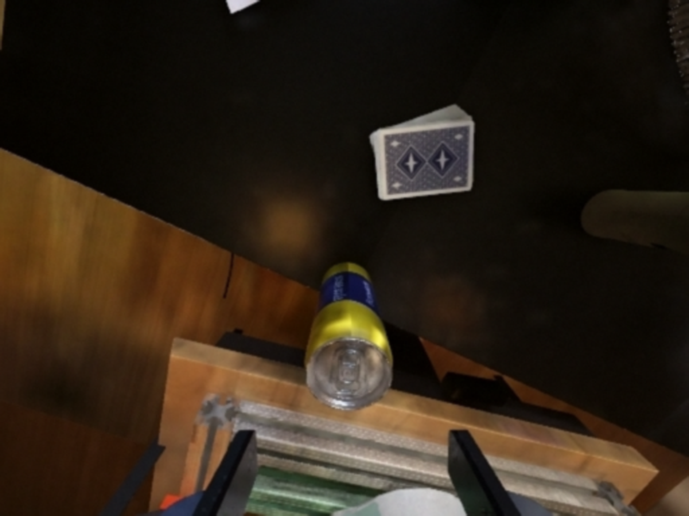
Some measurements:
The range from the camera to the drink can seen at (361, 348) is 150 millimeters.
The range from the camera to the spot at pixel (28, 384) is 1237 millimeters.
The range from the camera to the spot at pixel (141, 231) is 1022 millimeters.
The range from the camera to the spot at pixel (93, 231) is 1022 millimeters.
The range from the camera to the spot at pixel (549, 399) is 1266 millimeters.
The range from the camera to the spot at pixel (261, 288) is 1093 millimeters.
